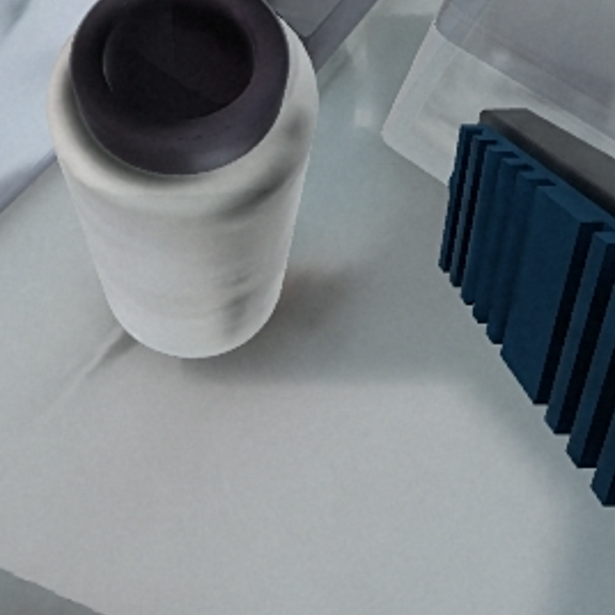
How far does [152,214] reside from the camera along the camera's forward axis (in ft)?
0.30

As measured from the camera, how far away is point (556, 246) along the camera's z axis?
6.5 centimetres

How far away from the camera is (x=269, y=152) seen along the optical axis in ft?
0.31

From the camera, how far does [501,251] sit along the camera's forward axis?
77 mm
